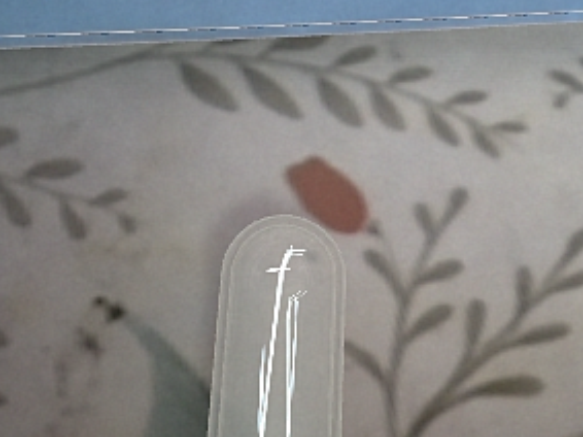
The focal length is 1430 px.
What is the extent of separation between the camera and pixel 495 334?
0.481 feet

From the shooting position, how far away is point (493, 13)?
0.150 metres

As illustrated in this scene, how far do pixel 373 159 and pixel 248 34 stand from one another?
19 mm

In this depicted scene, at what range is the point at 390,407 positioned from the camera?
0.141 metres

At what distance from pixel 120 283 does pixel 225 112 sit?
23mm

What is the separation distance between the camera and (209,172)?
14.8 cm

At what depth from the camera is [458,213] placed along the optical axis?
15.2cm

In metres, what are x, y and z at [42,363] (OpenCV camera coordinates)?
(-0.023, 0.014, 0.136)

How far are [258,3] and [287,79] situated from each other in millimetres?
17

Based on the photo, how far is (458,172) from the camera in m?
0.154

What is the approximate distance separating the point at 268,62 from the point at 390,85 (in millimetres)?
14

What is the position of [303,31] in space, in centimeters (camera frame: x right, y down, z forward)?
(0.1, -2.0, 15.0)

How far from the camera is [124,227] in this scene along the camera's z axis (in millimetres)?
144

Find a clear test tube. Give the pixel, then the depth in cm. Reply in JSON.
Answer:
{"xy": [260, 351], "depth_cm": 12.8}

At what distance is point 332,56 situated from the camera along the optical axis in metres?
0.157
